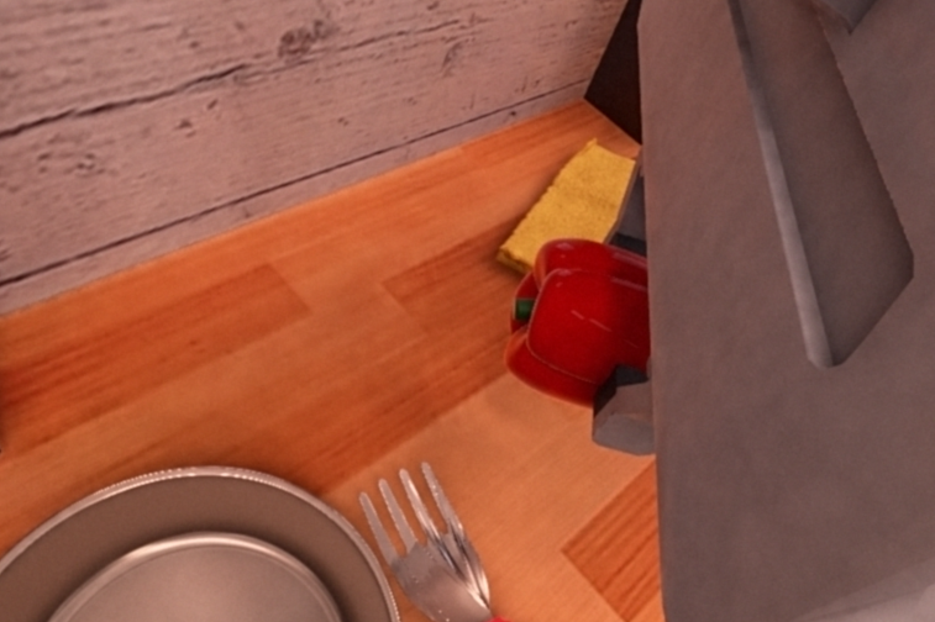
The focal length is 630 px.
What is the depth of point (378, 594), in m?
0.163
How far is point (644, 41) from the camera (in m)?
0.181
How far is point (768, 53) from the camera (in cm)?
11.2
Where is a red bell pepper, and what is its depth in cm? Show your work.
Pixel: (566, 320)
Endpoints: (567, 403), (597, 242)
Size in the image = √((597 − 567)² + (403 − 242)²) = 164 px
Physical size ≈ 4.4 cm
Depth = focal length × physical size / size in the image = 630 × 4.4 / 164 = 16.9 cm
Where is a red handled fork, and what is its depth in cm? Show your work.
Pixel: (426, 573)
Endpoints: (407, 599), (480, 558)
Size in the image = √((480 − 407)² + (599 − 558)²) = 84 px
Physical size ≈ 2.6 cm
Depth = focal length × physical size / size in the image = 630 × 2.6 / 84 = 19.5 cm
